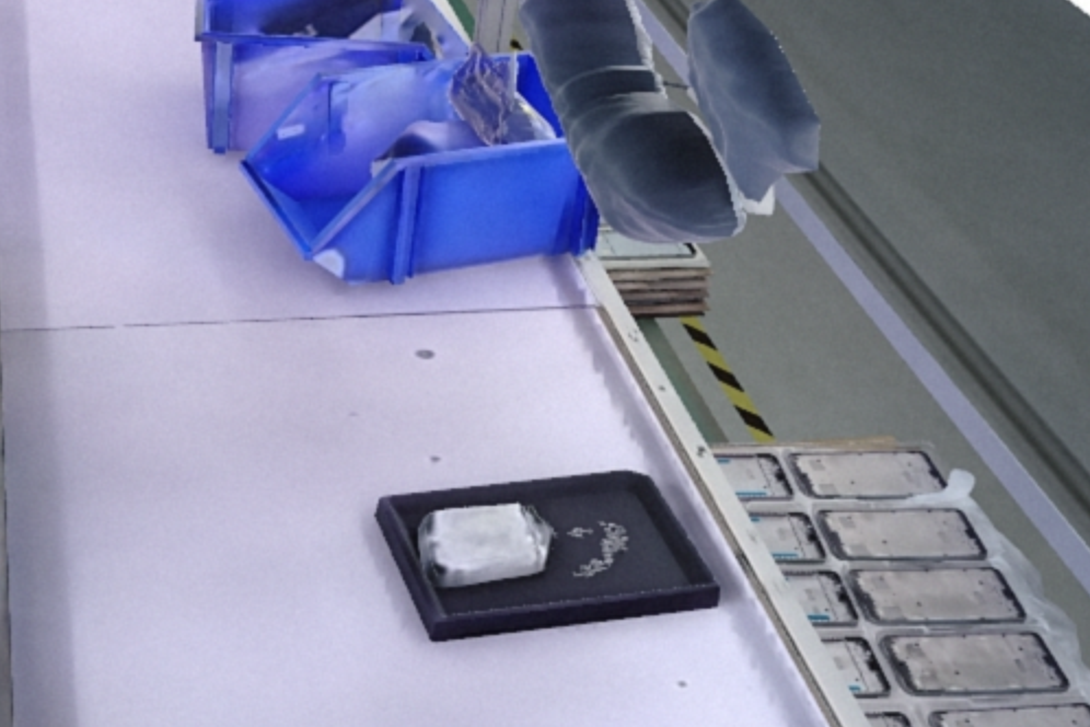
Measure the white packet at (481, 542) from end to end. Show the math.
Physical size ~ 11.7 cm
Opposite edges: (420, 553), (553, 531)
Size in the image = sqrt((553 - 420)**2 + (553 - 531)**2) = 135 px
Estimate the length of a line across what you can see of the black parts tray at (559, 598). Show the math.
Physical size ~ 25.0 cm
Opposite edges: (398, 570), (687, 535)
Size in the image = sqrt((687 - 398)**2 + (570 - 535)**2) = 291 px
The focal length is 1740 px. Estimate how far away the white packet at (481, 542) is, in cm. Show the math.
Distance = focal length * physical size / size in the image = 1740 * 11.7 / 135 = 150.8 cm
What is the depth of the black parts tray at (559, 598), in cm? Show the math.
Distance = focal length * physical size / size in the image = 1740 * 25.0 / 291 = 149.5 cm
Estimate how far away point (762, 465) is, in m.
1.957
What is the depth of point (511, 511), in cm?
144.7
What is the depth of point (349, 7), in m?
2.117
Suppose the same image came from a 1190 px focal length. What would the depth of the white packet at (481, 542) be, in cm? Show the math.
Distance = focal length * physical size / size in the image = 1190 * 11.7 / 135 = 103.1 cm
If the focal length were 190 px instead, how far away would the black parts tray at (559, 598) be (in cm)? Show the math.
Distance = focal length * physical size / size in the image = 190 * 25.0 / 291 = 16.3 cm
